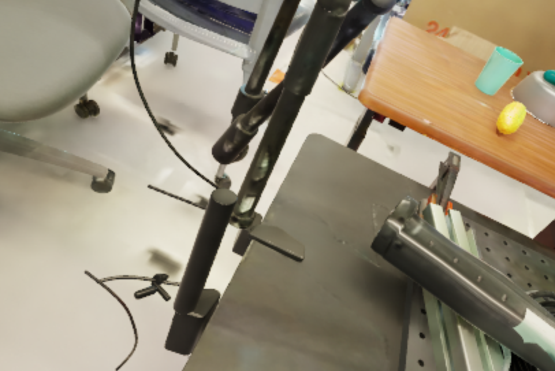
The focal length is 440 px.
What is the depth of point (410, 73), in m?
0.686
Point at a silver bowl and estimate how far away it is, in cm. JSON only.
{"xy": [550, 104], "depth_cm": 72.2}
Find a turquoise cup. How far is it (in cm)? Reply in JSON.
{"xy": [488, 85], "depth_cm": 72.2}
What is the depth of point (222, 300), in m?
0.355
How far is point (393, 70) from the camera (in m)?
0.669
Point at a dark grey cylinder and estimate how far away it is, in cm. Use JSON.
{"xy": [487, 289], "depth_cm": 33.9}
